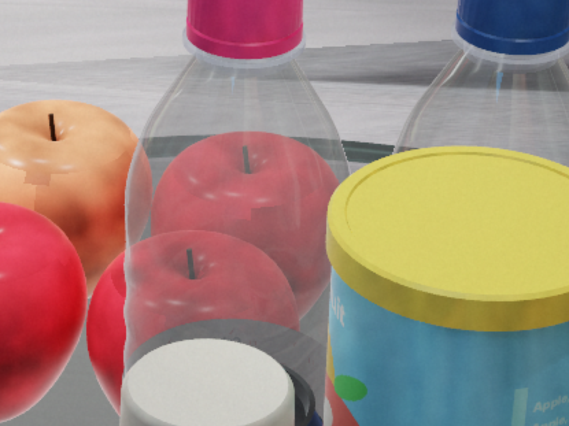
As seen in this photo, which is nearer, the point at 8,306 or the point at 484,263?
the point at 484,263

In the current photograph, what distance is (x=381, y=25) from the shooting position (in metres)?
1.968

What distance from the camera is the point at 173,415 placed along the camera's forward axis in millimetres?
526

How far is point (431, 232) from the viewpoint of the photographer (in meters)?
0.539

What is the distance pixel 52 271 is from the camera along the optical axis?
30.27 inches

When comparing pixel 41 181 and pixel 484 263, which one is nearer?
pixel 484 263

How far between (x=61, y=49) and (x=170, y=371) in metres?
1.389

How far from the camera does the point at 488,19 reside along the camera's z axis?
605 mm

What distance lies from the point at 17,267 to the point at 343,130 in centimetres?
105.5

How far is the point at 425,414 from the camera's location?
0.535 metres

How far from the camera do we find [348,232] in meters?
0.536

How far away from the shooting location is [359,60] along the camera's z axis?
190.9 cm

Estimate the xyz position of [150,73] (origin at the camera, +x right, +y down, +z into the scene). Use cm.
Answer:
(-10.8, -11.3, 188.0)

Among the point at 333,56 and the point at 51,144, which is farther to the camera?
the point at 333,56

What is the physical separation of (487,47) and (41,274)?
0.706 feet

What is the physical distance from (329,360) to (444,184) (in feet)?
0.166

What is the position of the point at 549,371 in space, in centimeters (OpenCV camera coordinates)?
(6.0, 3.6, 53.1)

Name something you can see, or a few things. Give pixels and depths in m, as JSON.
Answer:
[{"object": "red apple", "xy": [21, 299], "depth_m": 0.759}, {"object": "blue chips can", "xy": [432, 359], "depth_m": 0.527}]
